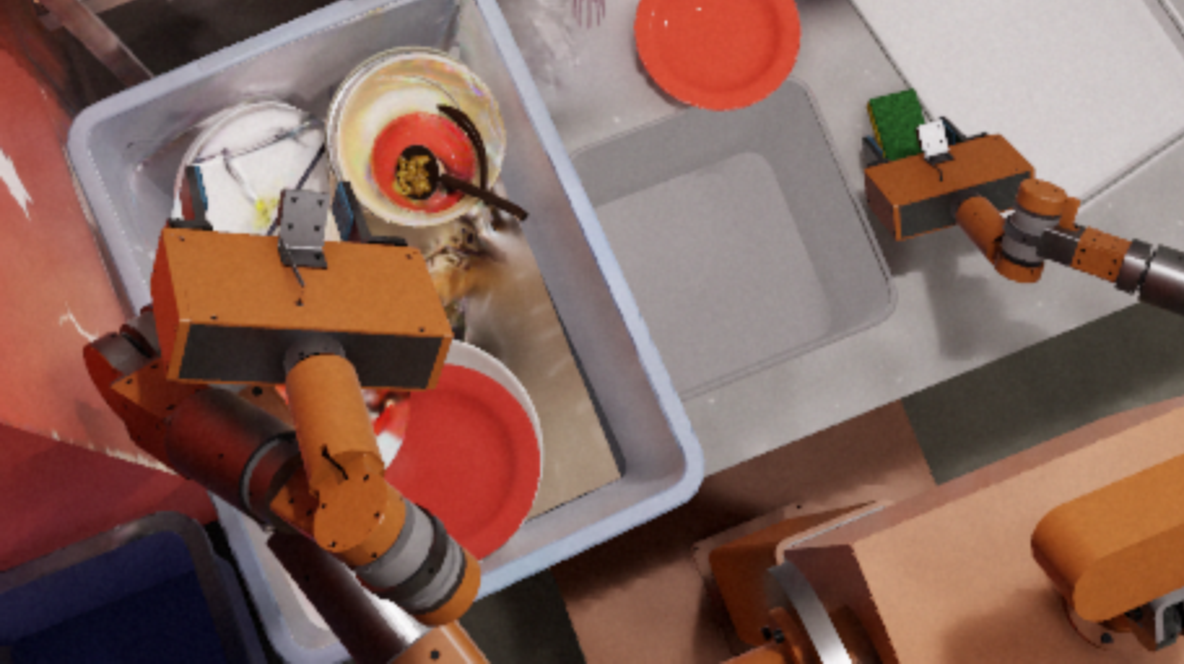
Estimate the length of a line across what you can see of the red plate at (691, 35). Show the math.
Physical span ≈ 19.2 cm
Edges: (633, 31), (802, 31)
Span in pixels = 802 - 633 = 169 px
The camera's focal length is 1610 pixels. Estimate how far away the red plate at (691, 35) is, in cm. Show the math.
Distance = focal length × physical span / span in pixels = 1610 × 19.2 / 169 = 182.9 cm
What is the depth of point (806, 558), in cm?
109.0
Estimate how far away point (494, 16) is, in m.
1.523
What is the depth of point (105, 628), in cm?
176.6
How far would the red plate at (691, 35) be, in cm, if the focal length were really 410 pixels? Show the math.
Distance = focal length × physical span / span in pixels = 410 × 19.2 / 169 = 46.6 cm
